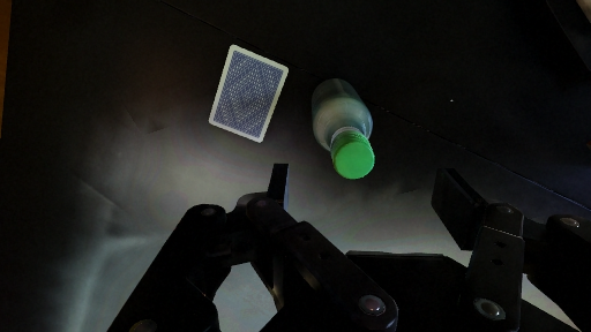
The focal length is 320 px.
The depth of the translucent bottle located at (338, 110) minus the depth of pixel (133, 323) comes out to 16.8 cm.
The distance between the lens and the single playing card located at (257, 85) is 34.0 cm.
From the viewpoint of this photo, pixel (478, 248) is 8.9 cm away.
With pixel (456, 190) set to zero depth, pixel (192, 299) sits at -5.9 cm.
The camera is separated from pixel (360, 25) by 31.5 cm.
